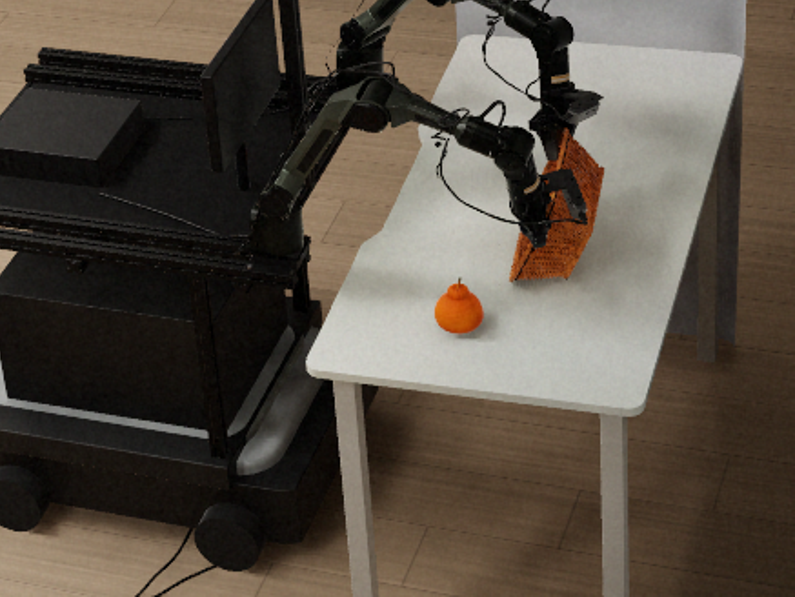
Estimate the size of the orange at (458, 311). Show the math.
Real size ≈ 8.4 cm
Opposite edges: (442, 328), (475, 294)
Apparent size = √((475 - 442)² + (328 - 294)²) = 47 px
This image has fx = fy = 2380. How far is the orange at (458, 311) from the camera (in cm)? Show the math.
Distance = focal length × real size / apparent size = 2380 × 8.4 / 47 = 425.4 cm
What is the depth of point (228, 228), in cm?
456.1
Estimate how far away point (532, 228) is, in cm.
417.8
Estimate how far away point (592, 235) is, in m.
4.45
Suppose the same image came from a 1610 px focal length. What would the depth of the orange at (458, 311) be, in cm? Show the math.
Distance = focal length × real size / apparent size = 1610 × 8.4 / 47 = 287.7 cm
